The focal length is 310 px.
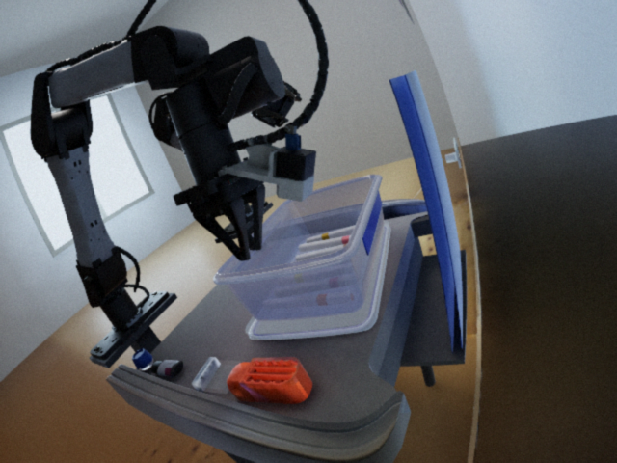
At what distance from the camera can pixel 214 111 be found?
303mm

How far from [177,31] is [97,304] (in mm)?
458

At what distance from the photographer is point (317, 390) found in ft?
0.878

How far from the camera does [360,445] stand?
18.8 cm

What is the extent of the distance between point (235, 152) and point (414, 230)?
0.326 m

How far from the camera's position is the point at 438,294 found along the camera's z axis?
446 mm

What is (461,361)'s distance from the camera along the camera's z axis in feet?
1.057

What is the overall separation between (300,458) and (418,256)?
0.413 meters

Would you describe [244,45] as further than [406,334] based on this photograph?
No

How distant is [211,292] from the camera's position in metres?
0.566

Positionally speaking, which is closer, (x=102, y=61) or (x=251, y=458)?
(x=251, y=458)

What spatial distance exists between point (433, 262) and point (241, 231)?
357 mm

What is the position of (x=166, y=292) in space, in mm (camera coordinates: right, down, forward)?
(-287, 124, 581)

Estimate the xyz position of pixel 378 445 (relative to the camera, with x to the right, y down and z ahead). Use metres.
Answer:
(0.050, 0.154, 0.186)

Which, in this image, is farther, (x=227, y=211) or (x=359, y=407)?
(x=227, y=211)

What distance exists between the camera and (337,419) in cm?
22.9

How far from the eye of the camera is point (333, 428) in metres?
0.204
